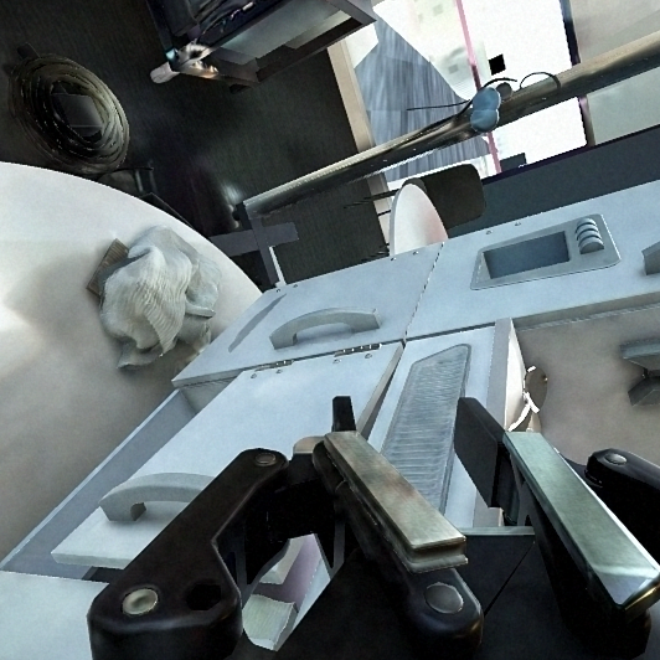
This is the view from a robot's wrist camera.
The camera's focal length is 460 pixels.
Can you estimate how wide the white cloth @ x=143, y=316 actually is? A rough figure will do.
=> 14 centimeters
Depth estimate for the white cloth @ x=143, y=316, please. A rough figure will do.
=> 56 centimeters
